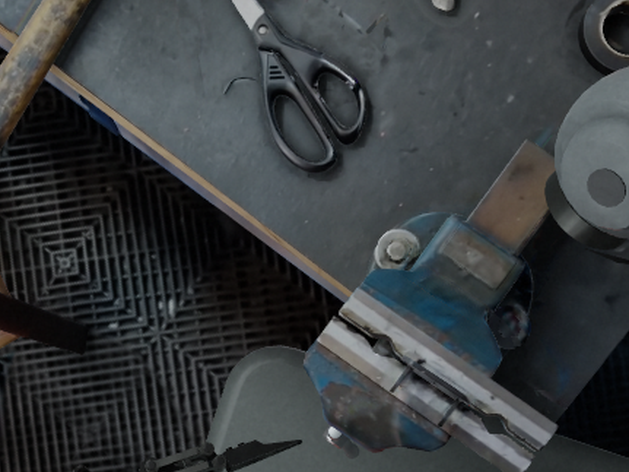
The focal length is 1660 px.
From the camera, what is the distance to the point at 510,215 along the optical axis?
113.6 cm

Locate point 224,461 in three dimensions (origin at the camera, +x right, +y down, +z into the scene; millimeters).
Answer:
(-66, 166, 1224)

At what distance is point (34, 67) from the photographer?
1.184 m

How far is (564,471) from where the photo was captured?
5.965 ft

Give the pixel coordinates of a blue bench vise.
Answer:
(445, 310)

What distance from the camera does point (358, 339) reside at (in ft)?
3.488

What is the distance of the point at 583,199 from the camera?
0.940 meters

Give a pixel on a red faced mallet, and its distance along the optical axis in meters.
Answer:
(66, 3), 1.187 meters

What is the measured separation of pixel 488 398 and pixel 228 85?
30.6 cm

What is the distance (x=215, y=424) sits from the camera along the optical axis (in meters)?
1.826

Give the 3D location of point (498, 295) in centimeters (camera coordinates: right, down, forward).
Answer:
(12.0, 4.0, 112.3)

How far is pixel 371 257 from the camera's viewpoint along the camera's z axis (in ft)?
3.885

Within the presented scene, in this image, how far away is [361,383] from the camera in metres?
1.069
